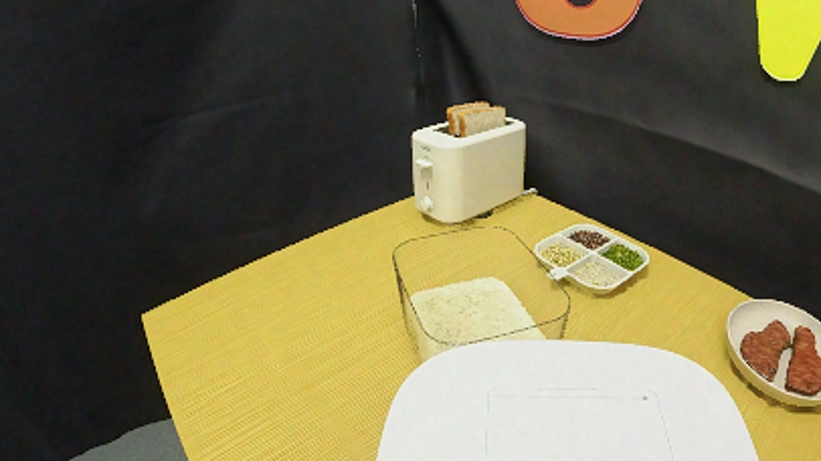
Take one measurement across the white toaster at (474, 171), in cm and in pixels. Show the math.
Real span ≈ 22.2 cm
Edges: (412, 176), (523, 168)
Span in the image = √((523 − 412)² + (176 − 168)²) = 111 px
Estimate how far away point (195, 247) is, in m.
1.092
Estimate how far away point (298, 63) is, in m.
0.972
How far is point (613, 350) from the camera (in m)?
0.317
